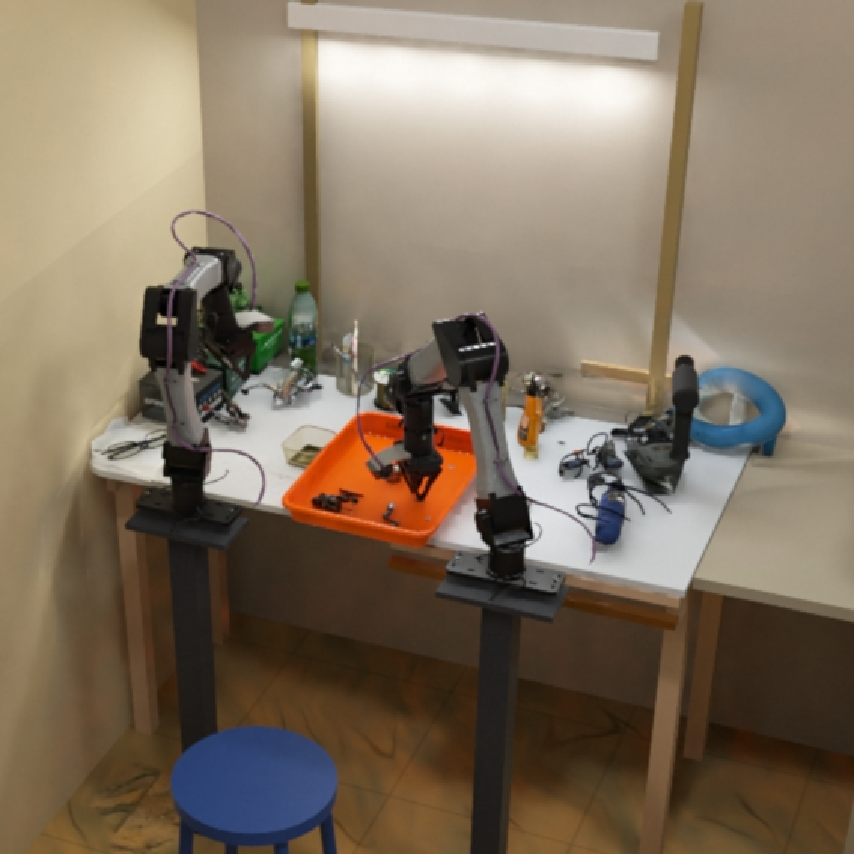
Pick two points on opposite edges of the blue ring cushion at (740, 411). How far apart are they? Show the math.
Actual size ≈ 15.7 cm
Opposite edges: (734, 450), (747, 370)
Size in the image = √((747 - 734)² + (450 - 370)²) = 81 px
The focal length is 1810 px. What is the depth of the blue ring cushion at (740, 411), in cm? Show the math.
Depth = focal length · actual size / size in the image = 1810 · 15.7 / 81 = 350.8 cm
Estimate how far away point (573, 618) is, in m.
4.05
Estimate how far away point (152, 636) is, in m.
4.15
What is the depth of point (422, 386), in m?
3.30
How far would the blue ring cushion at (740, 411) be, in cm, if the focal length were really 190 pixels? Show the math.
Depth = focal length · actual size / size in the image = 190 · 15.7 / 81 = 36.8 cm
